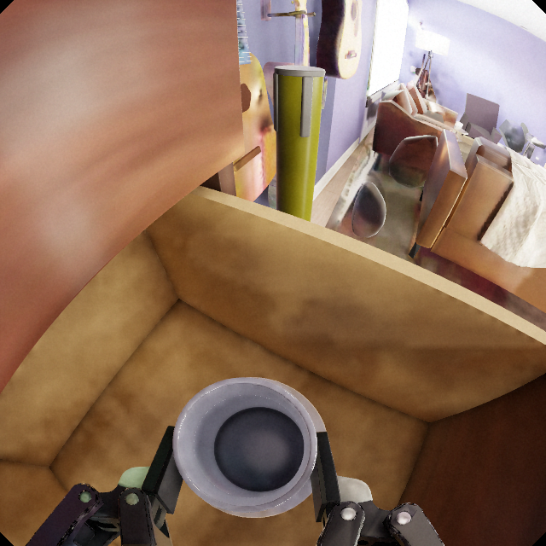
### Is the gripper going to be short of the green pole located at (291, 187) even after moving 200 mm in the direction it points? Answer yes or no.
Yes.

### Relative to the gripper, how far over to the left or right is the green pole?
Right 40 mm.

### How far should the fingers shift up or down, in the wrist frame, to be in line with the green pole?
Up 134 mm.

